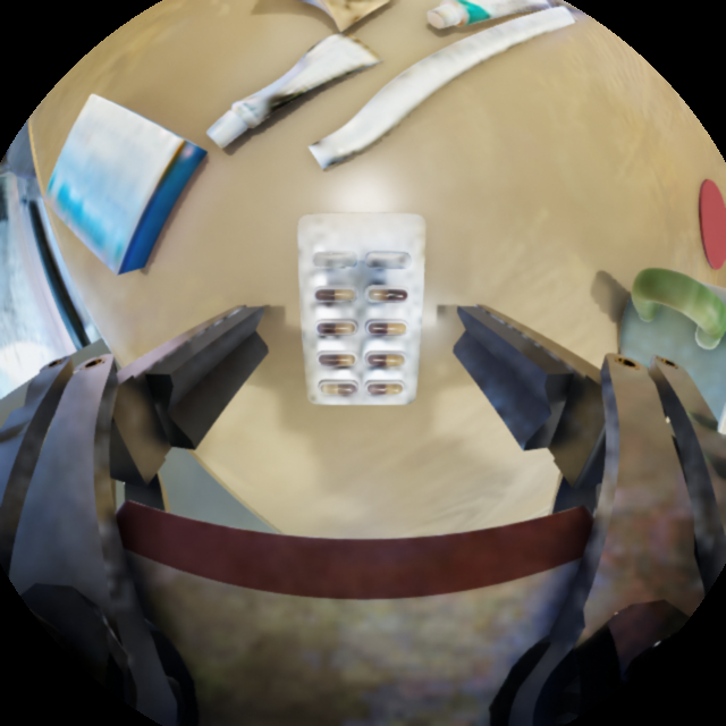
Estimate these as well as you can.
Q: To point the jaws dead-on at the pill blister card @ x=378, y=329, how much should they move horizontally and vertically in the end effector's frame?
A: right 8 millimeters, down 8 millimeters
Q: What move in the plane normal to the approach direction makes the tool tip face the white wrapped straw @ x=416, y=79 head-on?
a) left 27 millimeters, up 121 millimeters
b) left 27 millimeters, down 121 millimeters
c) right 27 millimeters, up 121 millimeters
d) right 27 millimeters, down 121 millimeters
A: c) right 27 millimeters, up 121 millimeters
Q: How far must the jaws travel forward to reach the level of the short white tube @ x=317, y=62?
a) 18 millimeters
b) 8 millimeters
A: a) 18 millimeters
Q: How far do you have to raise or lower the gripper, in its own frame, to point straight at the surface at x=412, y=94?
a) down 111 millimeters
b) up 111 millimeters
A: b) up 111 millimeters
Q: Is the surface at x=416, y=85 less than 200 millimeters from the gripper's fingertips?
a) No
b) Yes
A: b) Yes
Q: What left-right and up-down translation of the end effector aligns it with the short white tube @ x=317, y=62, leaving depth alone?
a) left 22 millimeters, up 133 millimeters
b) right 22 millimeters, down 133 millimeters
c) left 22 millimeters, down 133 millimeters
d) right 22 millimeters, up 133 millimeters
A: a) left 22 millimeters, up 133 millimeters
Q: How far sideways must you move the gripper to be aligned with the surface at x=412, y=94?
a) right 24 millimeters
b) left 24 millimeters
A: a) right 24 millimeters
